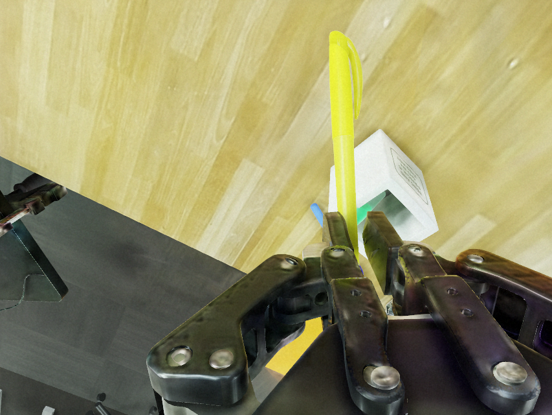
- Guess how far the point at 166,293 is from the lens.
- approximately 1.782 meters
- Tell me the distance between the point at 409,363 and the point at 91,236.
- approximately 1.766 meters
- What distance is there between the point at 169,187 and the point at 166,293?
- approximately 1.472 meters
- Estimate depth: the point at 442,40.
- approximately 0.300 meters
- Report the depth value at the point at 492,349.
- approximately 0.077 meters
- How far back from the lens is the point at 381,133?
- approximately 0.344 meters
